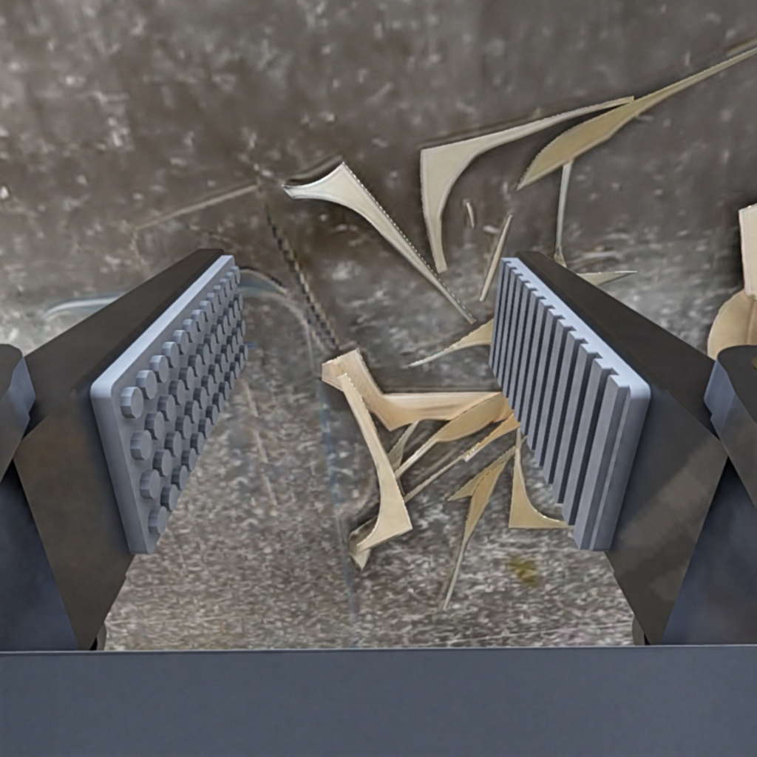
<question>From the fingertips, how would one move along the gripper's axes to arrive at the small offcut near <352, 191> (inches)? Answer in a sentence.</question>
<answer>The move is 0.2 inches left, 0.6 inches up and 2.0 inches forward.</answer>
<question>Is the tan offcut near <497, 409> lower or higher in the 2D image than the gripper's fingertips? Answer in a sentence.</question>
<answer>The tan offcut near <497, 409> is lower in the 2D image.</answer>
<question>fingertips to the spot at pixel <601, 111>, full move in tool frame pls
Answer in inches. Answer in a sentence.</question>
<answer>Using the gripper's own axes, the move from the fingertips to the spot at pixel <601, 111> is 2.4 inches right, 1.4 inches up and 2.3 inches forward.</answer>
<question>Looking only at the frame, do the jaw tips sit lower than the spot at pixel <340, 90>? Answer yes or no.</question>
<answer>Yes.</answer>
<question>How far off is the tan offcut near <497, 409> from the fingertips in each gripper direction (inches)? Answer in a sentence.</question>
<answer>The move is 1.6 inches right, 2.0 inches down and 2.0 inches forward.</answer>
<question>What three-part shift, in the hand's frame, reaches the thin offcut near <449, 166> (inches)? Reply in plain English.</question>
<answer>0.9 inches right, 0.9 inches up and 2.1 inches forward to reach the thin offcut near <449, 166>.</answer>
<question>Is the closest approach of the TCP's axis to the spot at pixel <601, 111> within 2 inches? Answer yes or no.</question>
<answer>No.</answer>
